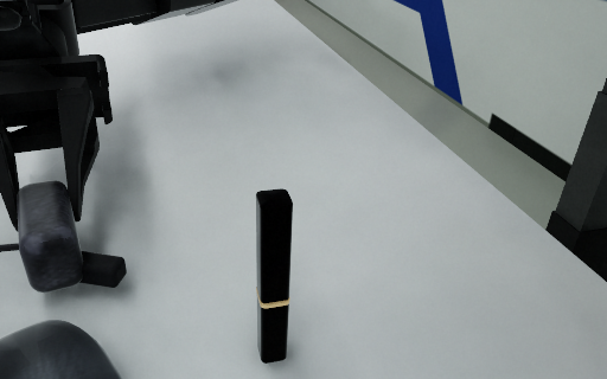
The estimated depth of the black power adapter at (51,265) from the camera is 281mm.
The estimated depth of the black lipstick tube at (269,225) from the camera is 222mm.
The estimated depth of the spot at pixel (421,295) from the camera is 318mm.
The estimated depth of the spot at pixel (112,320) from the camera is 291mm.
The estimated depth of the spot at pixel (289,226) from the camera is 226mm.
